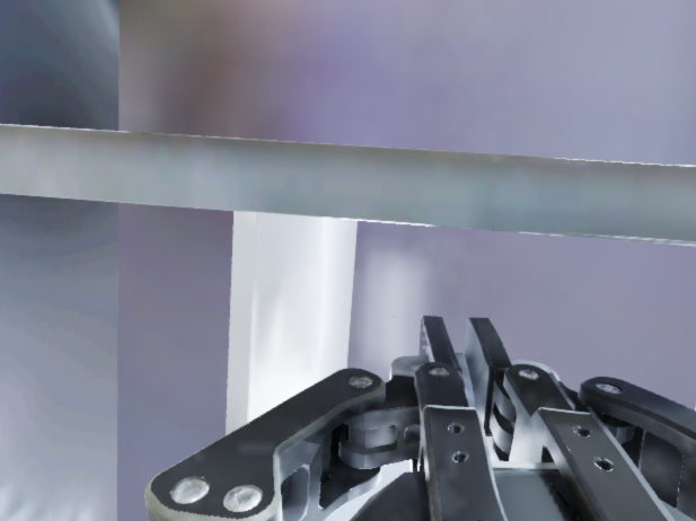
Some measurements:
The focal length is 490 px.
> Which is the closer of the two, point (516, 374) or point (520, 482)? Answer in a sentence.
Point (520, 482) is the nearer one.
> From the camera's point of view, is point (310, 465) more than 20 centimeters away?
no
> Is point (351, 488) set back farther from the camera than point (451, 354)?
no
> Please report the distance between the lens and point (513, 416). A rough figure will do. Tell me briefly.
Estimated at 12 centimeters.
